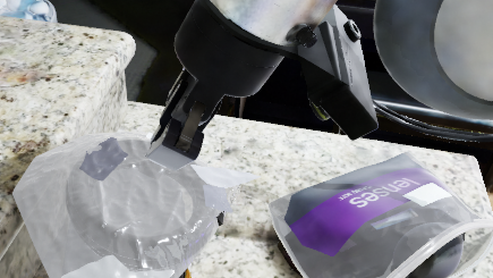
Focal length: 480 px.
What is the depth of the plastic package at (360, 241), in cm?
49.1
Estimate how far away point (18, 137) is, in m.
0.471
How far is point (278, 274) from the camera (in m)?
0.494
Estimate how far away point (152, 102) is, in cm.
213.1
